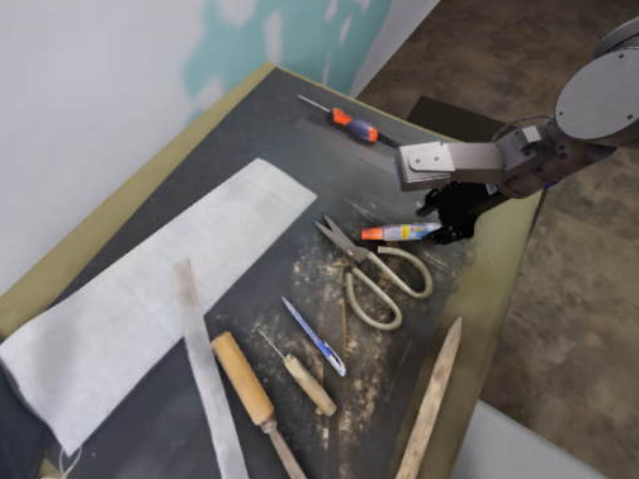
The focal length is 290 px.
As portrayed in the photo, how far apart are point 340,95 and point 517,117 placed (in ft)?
3.620

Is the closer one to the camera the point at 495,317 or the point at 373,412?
the point at 373,412

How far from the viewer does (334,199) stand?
0.536 metres

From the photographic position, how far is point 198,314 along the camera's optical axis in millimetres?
443

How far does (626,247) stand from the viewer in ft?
3.782

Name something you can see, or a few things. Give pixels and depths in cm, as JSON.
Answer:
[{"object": "white fabric sheet", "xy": [108, 330], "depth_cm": 42.4}, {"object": "dark grey work mat", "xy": [383, 375], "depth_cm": 43.8}]

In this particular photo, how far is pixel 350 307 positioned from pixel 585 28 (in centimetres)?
209.3

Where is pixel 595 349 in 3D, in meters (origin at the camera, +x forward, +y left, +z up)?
(1.016, -0.811, -0.320)

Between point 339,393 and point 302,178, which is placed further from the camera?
point 302,178

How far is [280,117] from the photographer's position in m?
0.601

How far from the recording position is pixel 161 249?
0.472m

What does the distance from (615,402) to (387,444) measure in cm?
94.5

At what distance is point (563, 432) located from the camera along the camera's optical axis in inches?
36.38

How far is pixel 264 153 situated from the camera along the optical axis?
0.560 metres

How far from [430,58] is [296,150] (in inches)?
52.47

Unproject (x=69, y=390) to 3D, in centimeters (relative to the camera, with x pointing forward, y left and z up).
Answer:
(39.3, 36.5, -21.3)

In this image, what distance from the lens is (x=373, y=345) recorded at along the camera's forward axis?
1.500 ft

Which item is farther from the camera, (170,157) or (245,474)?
(170,157)
